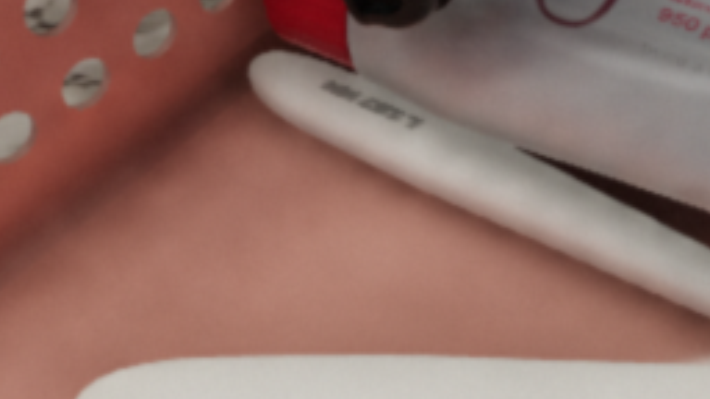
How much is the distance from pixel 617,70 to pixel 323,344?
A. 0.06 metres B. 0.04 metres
A.
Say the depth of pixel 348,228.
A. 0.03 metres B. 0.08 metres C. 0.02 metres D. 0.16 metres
D.
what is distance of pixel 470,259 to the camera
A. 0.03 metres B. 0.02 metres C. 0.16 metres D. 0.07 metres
C.
